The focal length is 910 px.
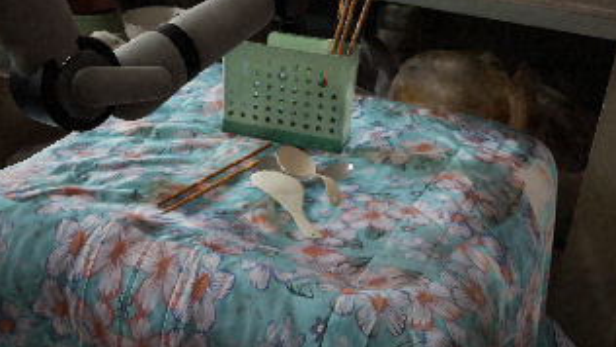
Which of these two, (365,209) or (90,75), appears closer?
(90,75)

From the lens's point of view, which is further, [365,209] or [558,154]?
[558,154]

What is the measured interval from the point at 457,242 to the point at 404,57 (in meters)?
0.864

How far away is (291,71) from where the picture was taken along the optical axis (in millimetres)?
1280

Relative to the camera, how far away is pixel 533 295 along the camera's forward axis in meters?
1.262

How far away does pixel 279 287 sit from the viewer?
3.184 ft

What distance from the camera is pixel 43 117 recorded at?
806 millimetres

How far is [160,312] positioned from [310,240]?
200mm

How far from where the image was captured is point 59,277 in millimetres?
1041

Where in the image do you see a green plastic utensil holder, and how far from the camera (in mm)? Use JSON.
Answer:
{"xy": [305, 94], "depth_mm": 1287}

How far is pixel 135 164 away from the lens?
1.222 m

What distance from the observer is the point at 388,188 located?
1.206 metres

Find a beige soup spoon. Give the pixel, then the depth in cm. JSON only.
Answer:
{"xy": [293, 164], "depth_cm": 124.5}

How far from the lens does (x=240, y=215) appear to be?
3.705 feet

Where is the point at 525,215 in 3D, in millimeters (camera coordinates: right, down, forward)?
(290, 57, 1242)

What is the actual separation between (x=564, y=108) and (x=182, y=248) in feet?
2.821

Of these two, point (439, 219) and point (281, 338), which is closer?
point (281, 338)

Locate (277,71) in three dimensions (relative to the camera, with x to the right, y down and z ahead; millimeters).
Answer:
(-43, -145, 1286)

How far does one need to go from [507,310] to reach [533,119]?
0.582m
